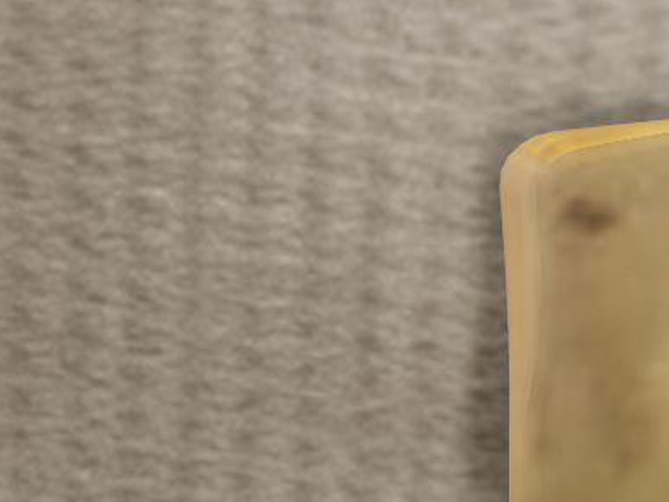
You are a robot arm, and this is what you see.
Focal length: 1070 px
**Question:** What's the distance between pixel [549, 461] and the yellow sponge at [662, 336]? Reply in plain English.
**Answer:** approx 26 millimeters

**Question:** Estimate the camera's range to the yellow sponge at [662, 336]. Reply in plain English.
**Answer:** Roughly 157 millimeters.

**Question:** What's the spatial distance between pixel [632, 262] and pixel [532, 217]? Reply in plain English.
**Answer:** About 16 millimeters apart.

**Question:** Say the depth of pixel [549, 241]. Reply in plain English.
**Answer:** That's 158 millimeters.

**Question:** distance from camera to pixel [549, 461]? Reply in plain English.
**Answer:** I'd say 161 millimeters.

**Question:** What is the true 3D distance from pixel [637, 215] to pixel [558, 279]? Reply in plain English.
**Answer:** 15 millimeters or so.

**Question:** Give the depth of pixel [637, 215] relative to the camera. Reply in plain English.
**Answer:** It's roughly 155 millimeters from the lens.

